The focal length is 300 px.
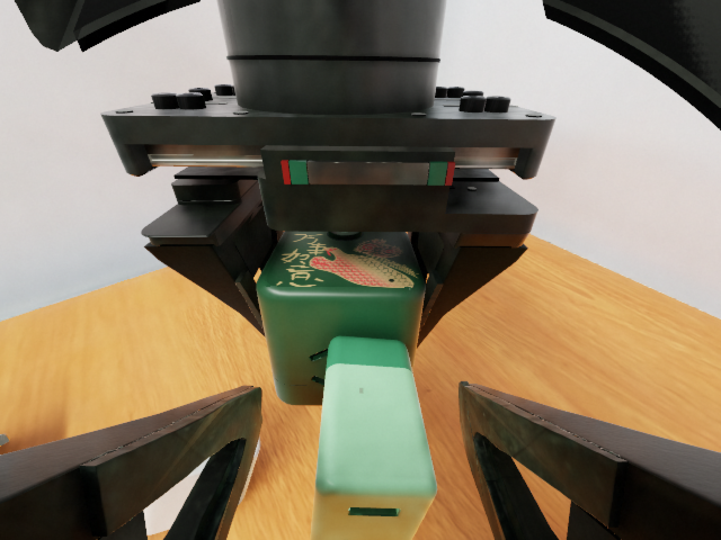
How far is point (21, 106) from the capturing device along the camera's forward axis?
280mm

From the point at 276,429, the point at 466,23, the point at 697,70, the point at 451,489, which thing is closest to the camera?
the point at 697,70

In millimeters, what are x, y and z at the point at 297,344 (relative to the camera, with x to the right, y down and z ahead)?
(-21, 26, 103)

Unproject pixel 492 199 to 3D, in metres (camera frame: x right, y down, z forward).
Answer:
(0.037, -0.020, 0.083)

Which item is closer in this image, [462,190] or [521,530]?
[521,530]

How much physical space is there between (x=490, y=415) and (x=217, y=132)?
0.090 meters

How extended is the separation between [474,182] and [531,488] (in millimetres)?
185

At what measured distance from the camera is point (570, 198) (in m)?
0.368

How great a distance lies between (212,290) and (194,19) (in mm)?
366

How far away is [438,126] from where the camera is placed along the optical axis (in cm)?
6.5

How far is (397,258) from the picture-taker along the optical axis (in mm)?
111

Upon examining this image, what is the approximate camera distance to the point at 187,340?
0.261 metres

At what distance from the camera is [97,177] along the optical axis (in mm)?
336

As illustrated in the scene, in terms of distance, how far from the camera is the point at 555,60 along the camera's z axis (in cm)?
33.1

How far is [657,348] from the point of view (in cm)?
25.1

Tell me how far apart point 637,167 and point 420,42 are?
14.42 inches

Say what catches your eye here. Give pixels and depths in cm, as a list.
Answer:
- light green plug [354,493]: 6.1 cm

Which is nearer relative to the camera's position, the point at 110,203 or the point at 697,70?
the point at 697,70
